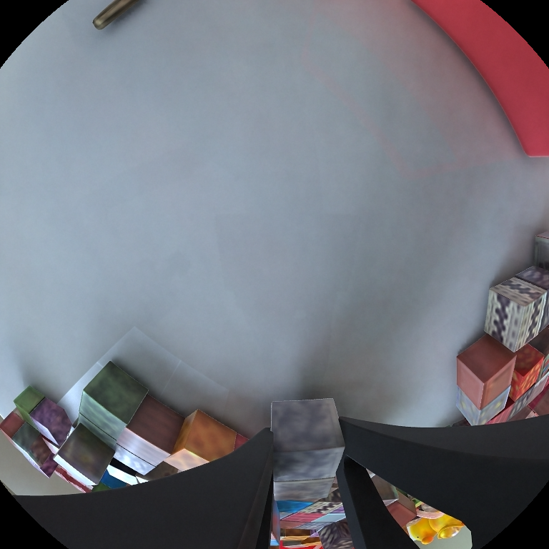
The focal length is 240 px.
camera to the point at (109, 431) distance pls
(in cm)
About 6.2 cm from the camera.

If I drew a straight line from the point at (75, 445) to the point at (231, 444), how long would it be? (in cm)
6.7 cm or so.

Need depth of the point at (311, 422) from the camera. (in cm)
Approximately 5.9 cm.

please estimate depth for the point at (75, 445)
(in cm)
About 5.2 cm.

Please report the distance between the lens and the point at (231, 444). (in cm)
I'd say 7.6 cm.

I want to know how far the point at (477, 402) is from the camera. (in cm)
Approximately 6.1 cm.

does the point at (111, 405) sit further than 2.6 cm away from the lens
Yep.

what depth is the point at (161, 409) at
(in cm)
Estimated at 7.7 cm.

